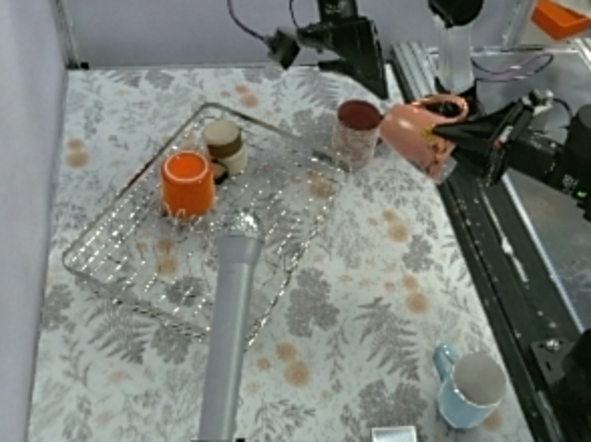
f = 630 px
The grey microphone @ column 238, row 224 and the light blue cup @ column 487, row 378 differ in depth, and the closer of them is the grey microphone.
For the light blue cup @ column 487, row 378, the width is ten centimetres.
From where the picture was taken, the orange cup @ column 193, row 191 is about one hundred four centimetres away.
